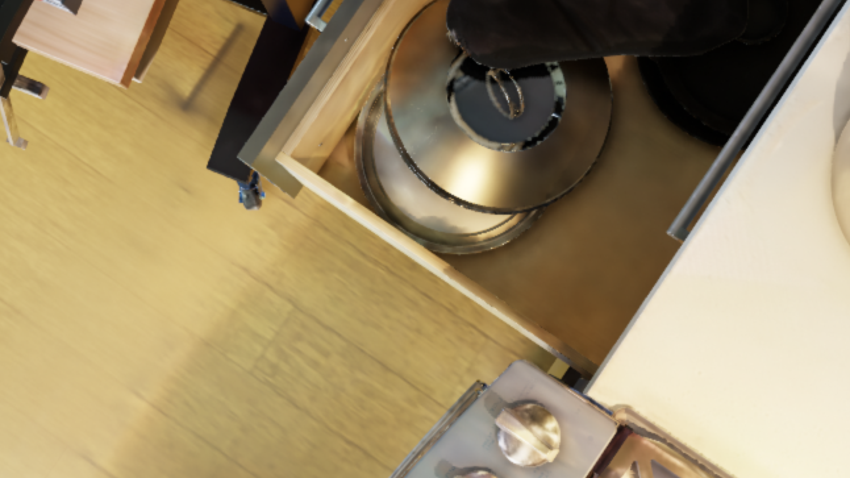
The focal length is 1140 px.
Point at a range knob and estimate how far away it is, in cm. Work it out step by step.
Location: (534, 429)
Endpoints: (523, 404), (535, 466)
Size in pixels = sqrt((535 - 523)^2 + (466 - 404)^2) = 63 px
Physical size ≈ 5.3 cm
Distance = focal length * physical size / size in pixels = 1140 * 5.3 / 63 = 95.9 cm
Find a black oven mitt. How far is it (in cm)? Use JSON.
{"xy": [628, 9], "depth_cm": 136.7}
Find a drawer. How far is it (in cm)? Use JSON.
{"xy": [749, 124], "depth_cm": 105.9}
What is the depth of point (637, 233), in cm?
144.0
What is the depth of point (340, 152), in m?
1.474
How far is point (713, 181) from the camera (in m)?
1.058
